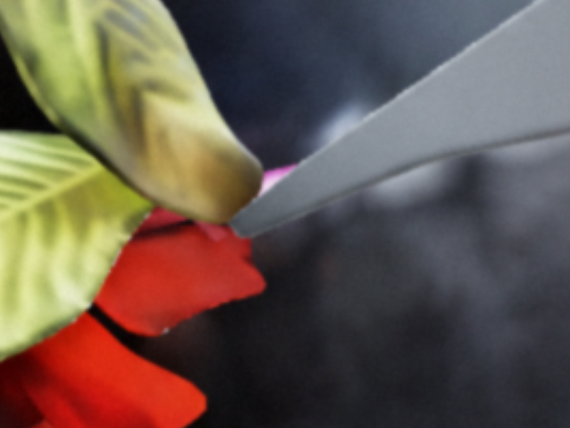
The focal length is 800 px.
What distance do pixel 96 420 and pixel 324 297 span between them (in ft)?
0.28

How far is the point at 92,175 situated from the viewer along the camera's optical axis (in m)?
0.17

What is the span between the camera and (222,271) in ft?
0.58

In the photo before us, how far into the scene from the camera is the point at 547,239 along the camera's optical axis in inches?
6.55

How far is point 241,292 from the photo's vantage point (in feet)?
0.57

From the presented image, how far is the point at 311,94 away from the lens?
21.0 centimetres

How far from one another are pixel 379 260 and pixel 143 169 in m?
0.10

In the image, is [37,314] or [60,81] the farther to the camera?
[37,314]

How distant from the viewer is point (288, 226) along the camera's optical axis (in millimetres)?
216

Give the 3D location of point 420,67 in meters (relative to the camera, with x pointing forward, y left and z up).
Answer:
(0.196, -0.030, 0.034)

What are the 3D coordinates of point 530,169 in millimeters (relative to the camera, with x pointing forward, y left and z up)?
(176, -49, 9)

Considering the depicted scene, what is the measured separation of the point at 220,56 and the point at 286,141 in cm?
2.9

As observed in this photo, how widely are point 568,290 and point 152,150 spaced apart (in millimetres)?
86

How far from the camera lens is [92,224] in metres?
0.16

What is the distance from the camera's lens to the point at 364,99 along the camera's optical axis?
0.20 m
